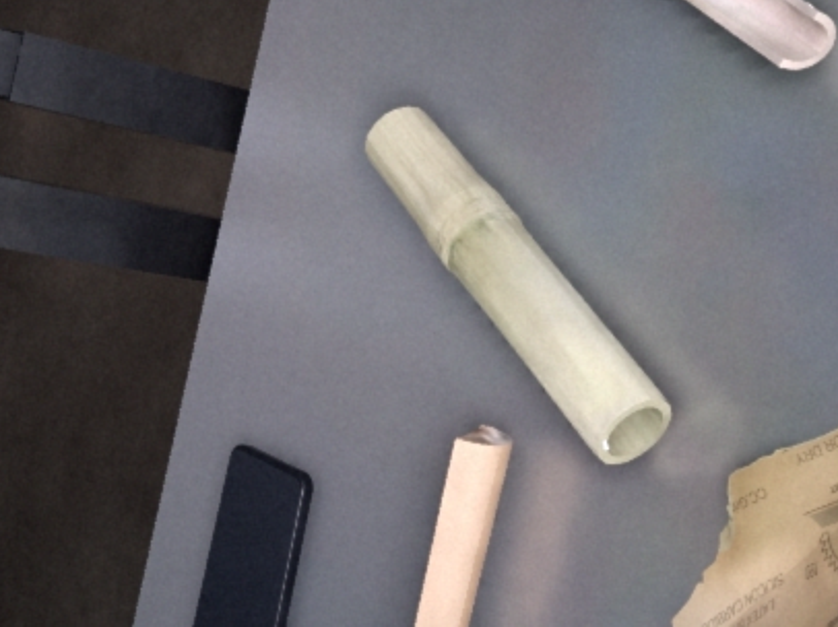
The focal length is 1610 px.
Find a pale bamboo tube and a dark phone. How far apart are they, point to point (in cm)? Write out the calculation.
Pale bamboo tube: pixel (620, 430), depth: about 75.7 cm
Dark phone: pixel (254, 570), depth: about 94.8 cm
Difference in the image plane: about 21.4 cm
Depth difference = 94.8 - 75.7 = 19.1 cm
Straight-line distance = sqrt(difference in the image plane^2 + depth difference^2) = sqrt(21.4^2 + 19.1^2) = 28.7 cm
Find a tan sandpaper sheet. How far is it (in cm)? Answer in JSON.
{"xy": [814, 500], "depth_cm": 68.1}
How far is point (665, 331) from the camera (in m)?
0.76
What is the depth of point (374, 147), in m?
0.88
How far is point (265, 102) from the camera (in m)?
1.03
